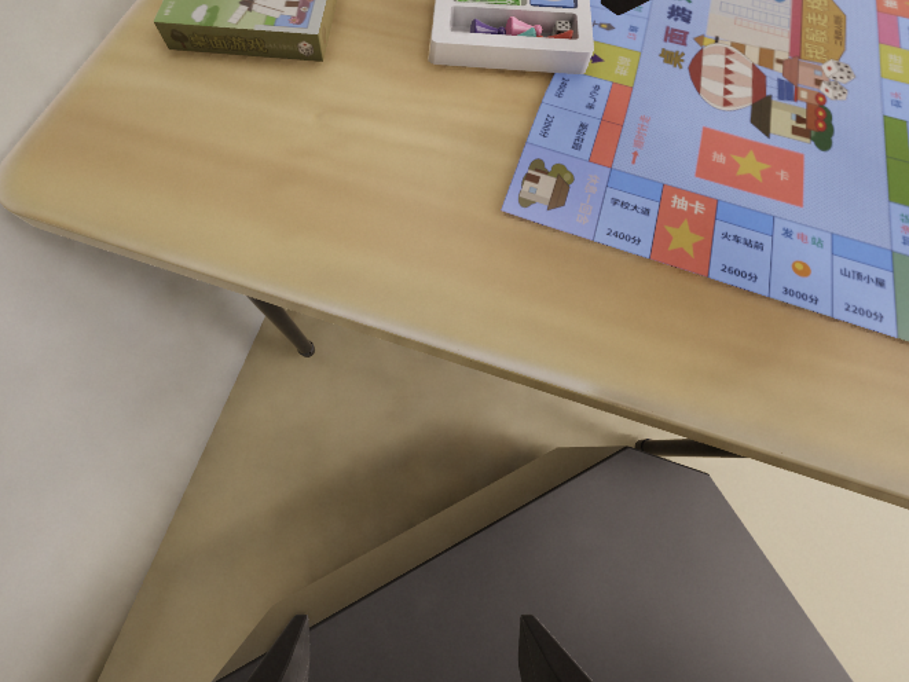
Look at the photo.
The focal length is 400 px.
> How far away along the pointing direction is the white game tray at x=450, y=47 from the gripper fingertips in mm? Answer in JSON.
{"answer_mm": 228}
> Is the spot at pixel x=627, y=85 still farther away than 300 mm along the line the tool tip is pointing? Answer in JSON.
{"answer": false}
> Which way, and how far, should the hand shift sideways to be centered on the white game tray at x=450, y=47 in mm? Answer in JSON. Positive means right.
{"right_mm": 34}
> how far do the fingers have to go forward to get to the spot at pixel x=520, y=241
[mm] Answer in JSON.
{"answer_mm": 167}
> State the gripper-frame displacement from the fingertips to the spot at pixel x=785, y=72. [mm] Answer in JSON. Use signs: + is right and down and forward.
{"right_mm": 279, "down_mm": -208, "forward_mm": 235}
> Horizontal and vertical move so the jaws point at the spot at pixel x=627, y=85 in mm? Answer in JSON. Count right and down as positive.
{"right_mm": 161, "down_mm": -196}
> teleop check: sideways distance from claw to the spot at pixel x=520, y=241 in mm? Answer in JSON. Use signs: + is right.
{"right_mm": 72}
